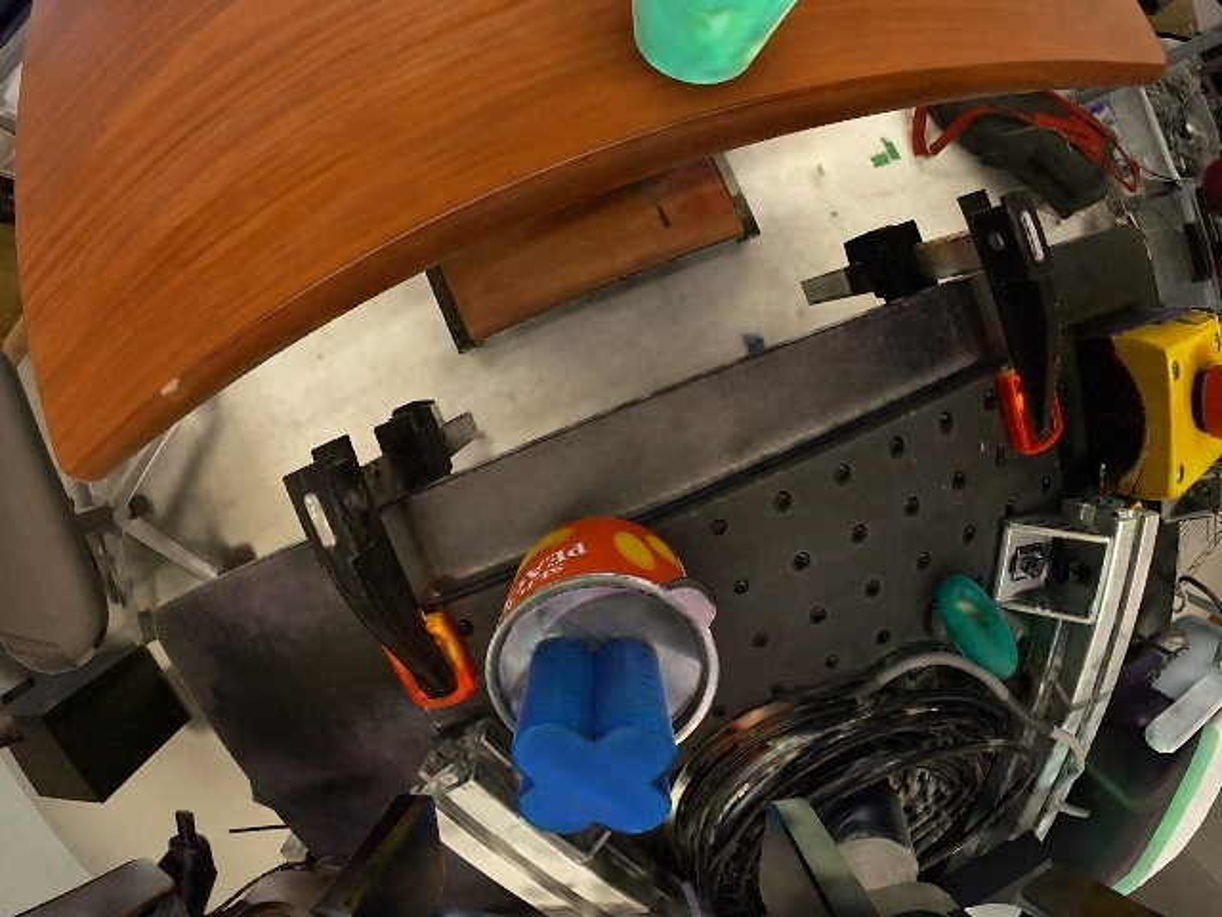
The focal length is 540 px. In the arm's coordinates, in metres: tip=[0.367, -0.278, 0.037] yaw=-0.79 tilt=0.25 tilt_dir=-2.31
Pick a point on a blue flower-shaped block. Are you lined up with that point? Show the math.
Blue flower-shaped block: at (613, 767)
Spot straight below the gripper: (600, 766)
Error right in the picture ~ 0.003 m
Error up in the picture ~ 0.000 m
Picture right, in the arm's axes = (cos(yaw), sin(yaw)) = (cos(-0.79), sin(-0.79)) = (0.704, -0.710)
Picture up, in the arm's axes = (-sin(yaw), cos(yaw)) = (0.710, 0.704)
Move = error right * picture right + error up * picture up = 0.003 * (0.704, -0.710) + 0.000 * (0.710, 0.704) = (0.002, -0.002) m
Target = tip + move = (0.367, -0.278) + (0.002, -0.002) = (0.369, -0.280) m
Distance to move = sqrt(0.002**2 + (-0.002)**2) = 0.003 m
Lined up (within 0.02 m)? 0.003 < 0.02, so yes
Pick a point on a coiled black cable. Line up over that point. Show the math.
Coiled black cable: at (762, 757)
Spot straight below the gripper: (600, 766)
Error right in the picture ~ 0.062 m
Error up in the picture ~ -0.059 m
Picture right, in the arm's axes = (cos(yaw), sin(yaw)) = (cos(-0.79), sin(-0.79)) = (0.704, -0.710)
Picture up, in the arm's axes = (-sin(yaw), cos(yaw)) = (0.710, 0.704)
Move = error right * picture right + error up * picture up = 0.062 * (0.704, -0.710) + (-0.059) * (0.710, 0.704) = (0.002, -0.086) m
Target = tip + move = (0.367, -0.278) + (0.002, -0.086) = (0.369, -0.364) m
Distance to move = sqrt(0.002**2 + (-0.086)**2) = 0.086 m
Lined up to begin with (within 0.02 m)? 0.086 >= 0.02, so no
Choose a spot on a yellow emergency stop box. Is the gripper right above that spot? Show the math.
Yellow emergency stop box: at (1159, 379)
Spot straight below the gripper: (600, 766)
Error right in the picture ~ 0.238 m
Error up in the picture ~ 0.095 m
Picture right, in the arm's axes = (cos(yaw), sin(yaw)) = (cos(-0.79), sin(-0.79)) = (0.704, -0.710)
Picture up, in the arm's axes = (-sin(yaw), cos(yaw)) = (0.710, 0.704)
Move = error right * picture right + error up * picture up = 0.238 * (0.704, -0.710) + 0.095 * (0.710, 0.704) = (0.235, -0.102) m
Target = tip + move = (0.367, -0.278) + (0.235, -0.102) = (0.602, -0.380) m
Distance to move = sqrt(0.235**2 + (-0.102)**2) = 0.256 m
Lined up (within 0.02 m)? 0.256 >= 0.02, so no
